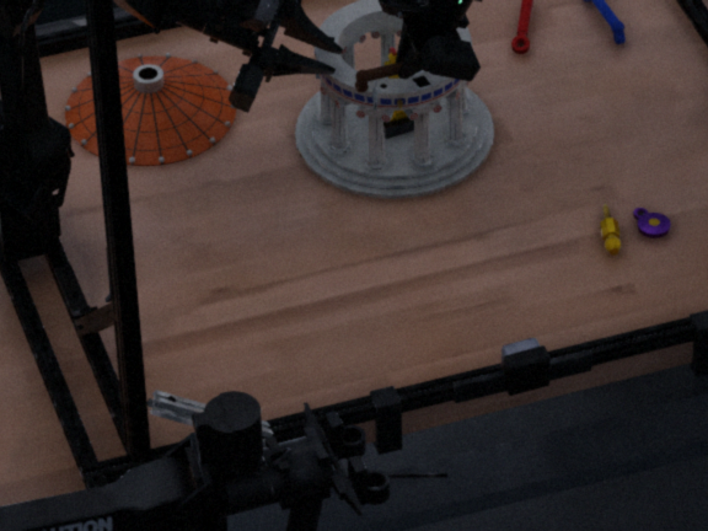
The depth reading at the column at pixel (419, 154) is 443 centimeters.
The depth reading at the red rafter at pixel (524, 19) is 464 centimeters.
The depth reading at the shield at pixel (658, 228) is 436 centimeters.
